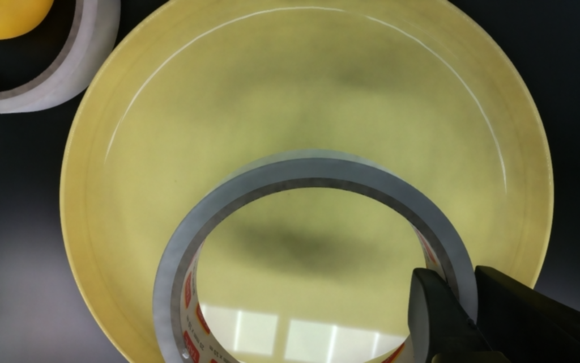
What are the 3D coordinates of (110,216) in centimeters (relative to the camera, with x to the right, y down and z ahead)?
(-7.5, 1.5, 15.5)

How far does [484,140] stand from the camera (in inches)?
5.83

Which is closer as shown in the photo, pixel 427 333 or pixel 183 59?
pixel 427 333

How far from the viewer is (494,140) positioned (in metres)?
0.147

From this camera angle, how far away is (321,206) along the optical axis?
155 millimetres

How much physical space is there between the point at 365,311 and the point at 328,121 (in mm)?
86

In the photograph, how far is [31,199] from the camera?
160 mm

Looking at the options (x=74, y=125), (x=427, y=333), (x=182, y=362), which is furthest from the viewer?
(x=74, y=125)

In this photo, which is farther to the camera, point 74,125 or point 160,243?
point 160,243

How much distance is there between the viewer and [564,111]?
0.492 ft

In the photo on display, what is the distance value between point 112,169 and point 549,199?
16.9 cm

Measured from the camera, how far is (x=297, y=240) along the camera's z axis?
0.159 metres

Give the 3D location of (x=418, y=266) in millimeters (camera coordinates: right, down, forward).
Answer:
(56, 37, 161)

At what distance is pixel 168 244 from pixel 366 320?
0.106m

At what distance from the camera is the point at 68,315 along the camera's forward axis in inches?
6.78

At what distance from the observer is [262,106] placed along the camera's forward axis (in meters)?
0.146

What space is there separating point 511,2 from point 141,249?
0.179 meters
